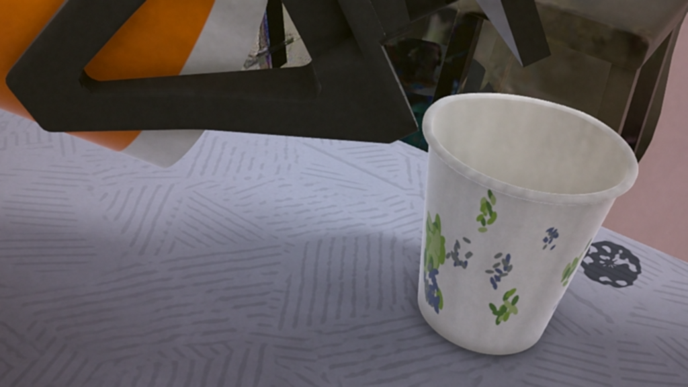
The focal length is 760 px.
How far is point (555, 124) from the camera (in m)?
0.293
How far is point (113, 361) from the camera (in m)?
0.259
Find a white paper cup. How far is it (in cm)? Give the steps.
Position in the image: (499, 154)
Opposite edges: (524, 349), (531, 98)
Apparent span = √((531 − 524)² + (349 − 98)²) = 251 px
Real span ≈ 9.6 cm
Distance from the camera = focal length × real span ÷ apparent span = 760 × 9.6 ÷ 251 = 29.1 cm
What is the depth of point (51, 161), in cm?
35.2
